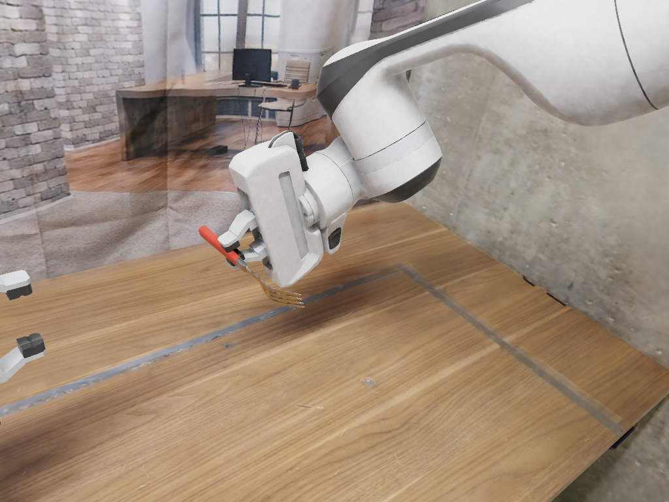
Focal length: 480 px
- the spot at 7,373 z distance from camera (mm): 410
- measured distance the spot at 177,80 to the fork seen at 210,237 (mm): 405
- farther from camera (the spot at 539,6 vs the fork seen at 210,237): fork seen at 210,237
- the spot at 455,108 rearward offset from the spot at 0,180 (mm): 340
- closest to lens, the spot at 423,499 or the spot at 553,255: spot at 423,499
